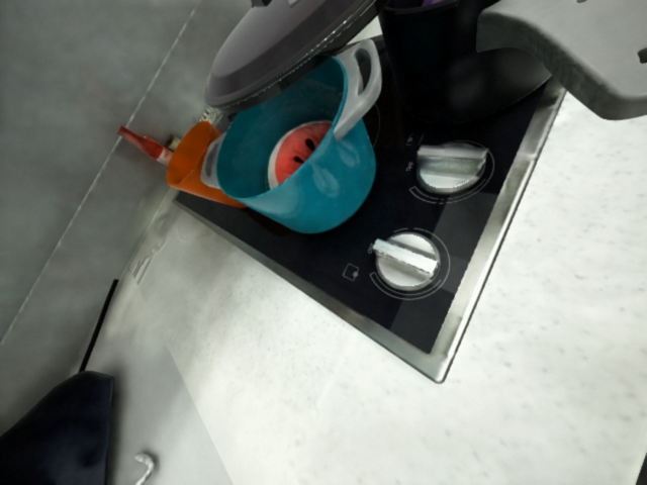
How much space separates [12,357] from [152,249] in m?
0.28

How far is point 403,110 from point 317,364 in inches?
9.24

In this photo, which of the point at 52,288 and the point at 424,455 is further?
the point at 52,288

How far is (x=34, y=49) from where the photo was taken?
27.0 cm

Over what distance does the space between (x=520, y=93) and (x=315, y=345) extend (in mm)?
225

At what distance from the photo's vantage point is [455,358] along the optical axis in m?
0.12

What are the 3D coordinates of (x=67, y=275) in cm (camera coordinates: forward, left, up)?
(34.9, 46.4, -5.9)

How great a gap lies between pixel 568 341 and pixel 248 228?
0.881 ft

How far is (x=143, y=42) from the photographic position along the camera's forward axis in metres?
0.34

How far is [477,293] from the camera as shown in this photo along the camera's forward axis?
0.377ft

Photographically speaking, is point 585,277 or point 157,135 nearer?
point 585,277

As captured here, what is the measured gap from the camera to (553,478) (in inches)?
3.42

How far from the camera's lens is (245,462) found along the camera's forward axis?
0.16 metres

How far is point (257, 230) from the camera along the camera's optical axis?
0.23m

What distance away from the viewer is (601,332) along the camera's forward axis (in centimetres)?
9.2

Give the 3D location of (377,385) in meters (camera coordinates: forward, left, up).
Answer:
(0.130, -0.036, -0.096)

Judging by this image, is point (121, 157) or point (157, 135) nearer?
point (121, 157)
